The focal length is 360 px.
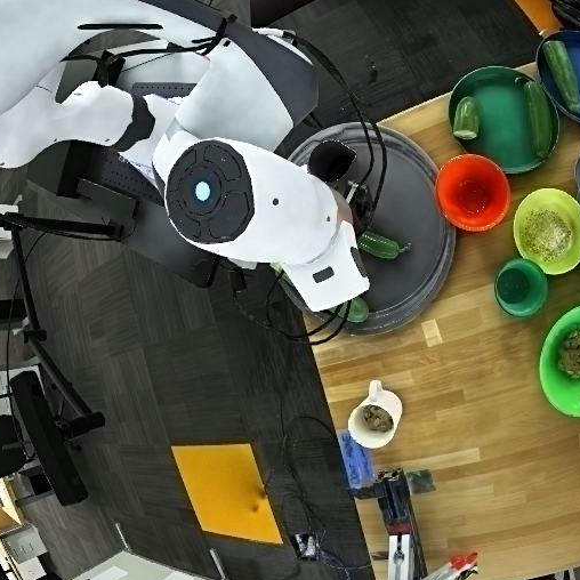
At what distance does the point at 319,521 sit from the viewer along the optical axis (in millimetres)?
1458

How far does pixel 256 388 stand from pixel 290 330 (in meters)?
0.336

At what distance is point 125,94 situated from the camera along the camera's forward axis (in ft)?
1.715

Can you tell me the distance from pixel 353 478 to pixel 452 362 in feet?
0.933

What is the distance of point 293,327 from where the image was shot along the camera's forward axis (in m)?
1.489

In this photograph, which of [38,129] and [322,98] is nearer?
[38,129]

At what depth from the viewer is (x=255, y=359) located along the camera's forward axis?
5.200ft

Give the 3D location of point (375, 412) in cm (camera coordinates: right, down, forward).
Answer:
(13.7, 19.5, 53.4)

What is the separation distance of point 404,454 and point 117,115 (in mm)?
766

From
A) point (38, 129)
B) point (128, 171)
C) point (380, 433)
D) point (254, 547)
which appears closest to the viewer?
point (38, 129)

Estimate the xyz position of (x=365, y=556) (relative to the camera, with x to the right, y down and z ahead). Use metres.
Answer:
(0.379, 1.275, 1.346)

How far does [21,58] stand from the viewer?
140 millimetres

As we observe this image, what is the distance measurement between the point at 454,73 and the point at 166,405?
2.180 m

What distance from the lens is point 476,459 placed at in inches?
19.24

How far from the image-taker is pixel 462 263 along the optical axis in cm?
50.0

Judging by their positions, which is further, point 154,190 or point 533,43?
point 533,43

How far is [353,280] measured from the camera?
0.328 metres
